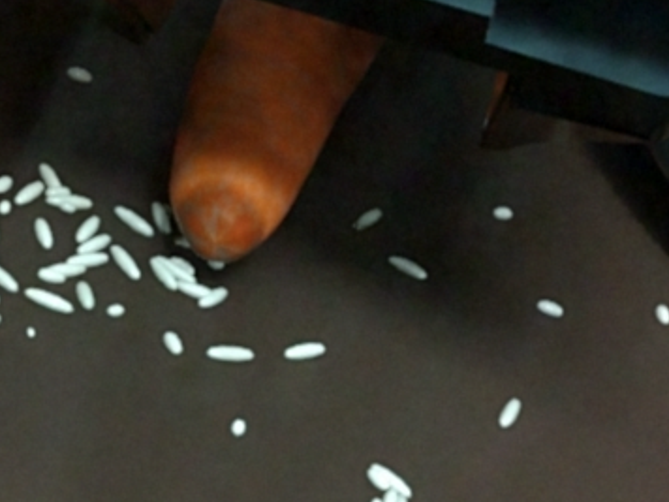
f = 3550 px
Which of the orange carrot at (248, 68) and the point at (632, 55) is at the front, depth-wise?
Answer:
the point at (632, 55)
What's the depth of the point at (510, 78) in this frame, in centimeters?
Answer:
about 41.8 cm
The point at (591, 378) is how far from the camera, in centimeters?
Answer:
about 46.9 cm
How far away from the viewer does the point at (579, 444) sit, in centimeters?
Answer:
about 45.7 cm
